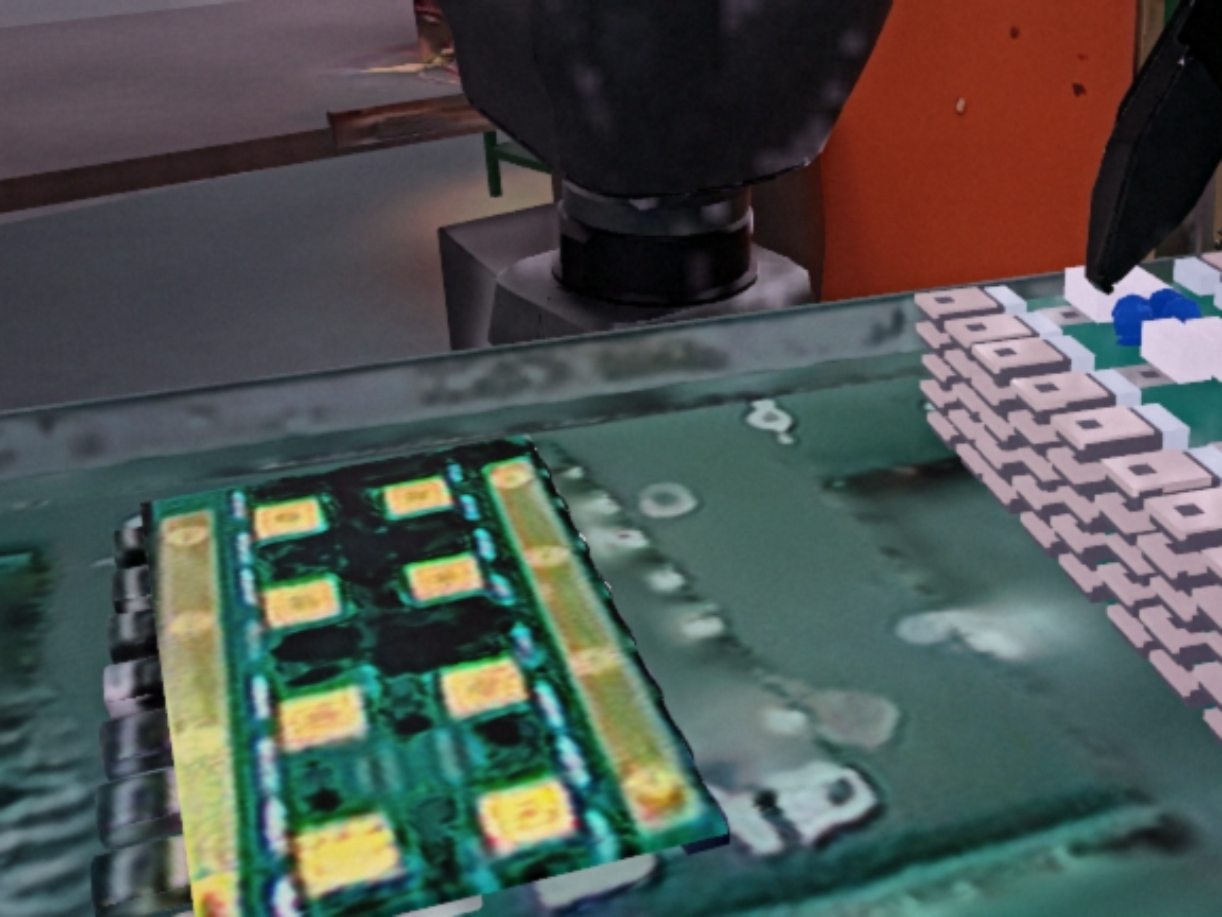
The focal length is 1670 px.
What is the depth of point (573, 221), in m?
0.734
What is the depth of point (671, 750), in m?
0.301
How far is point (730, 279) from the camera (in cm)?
74.6
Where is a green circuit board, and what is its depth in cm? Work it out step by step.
Position in the image: (489, 697)
Endpoints: (100, 744), (636, 648)
Size in pixels = sqrt((636 - 100)^2 + (744 - 648)^2) = 545 px
Real size ≈ 10.3 cm
Distance from the camera = focal length * real size / size in pixels = 1670 * 10.3 / 545 = 31.6 cm
